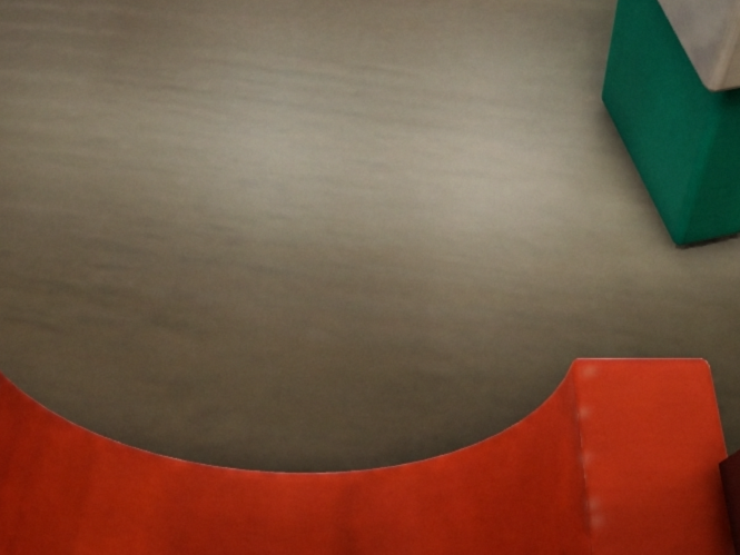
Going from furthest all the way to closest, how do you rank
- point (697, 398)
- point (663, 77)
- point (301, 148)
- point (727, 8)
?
point (301, 148) → point (663, 77) → point (727, 8) → point (697, 398)

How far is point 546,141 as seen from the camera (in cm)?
15.1

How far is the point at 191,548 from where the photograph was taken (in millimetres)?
86

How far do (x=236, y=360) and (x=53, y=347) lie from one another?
0.89 inches

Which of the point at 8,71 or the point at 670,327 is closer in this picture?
the point at 670,327

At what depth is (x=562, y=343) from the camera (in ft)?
0.431

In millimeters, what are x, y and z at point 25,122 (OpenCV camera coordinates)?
(-49, -22, 158)

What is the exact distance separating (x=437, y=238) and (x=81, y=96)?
5.9 cm

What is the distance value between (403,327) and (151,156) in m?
0.046

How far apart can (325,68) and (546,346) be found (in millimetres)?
58

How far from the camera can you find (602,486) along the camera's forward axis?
0.227ft

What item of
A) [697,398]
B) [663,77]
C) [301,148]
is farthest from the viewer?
[301,148]

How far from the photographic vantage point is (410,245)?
14.1 cm

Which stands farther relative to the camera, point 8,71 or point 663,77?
point 8,71

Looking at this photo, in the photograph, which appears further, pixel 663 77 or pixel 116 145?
pixel 116 145

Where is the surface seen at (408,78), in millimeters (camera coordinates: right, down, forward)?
(6, -30, 160)

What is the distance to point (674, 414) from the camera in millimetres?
72

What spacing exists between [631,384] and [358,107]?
91mm

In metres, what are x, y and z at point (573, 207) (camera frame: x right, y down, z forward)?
(0.027, -0.009, 0.144)

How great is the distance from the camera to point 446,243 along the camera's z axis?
141 mm

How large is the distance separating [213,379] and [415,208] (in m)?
0.036

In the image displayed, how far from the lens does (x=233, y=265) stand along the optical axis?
141 mm

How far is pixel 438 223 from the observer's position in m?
0.143
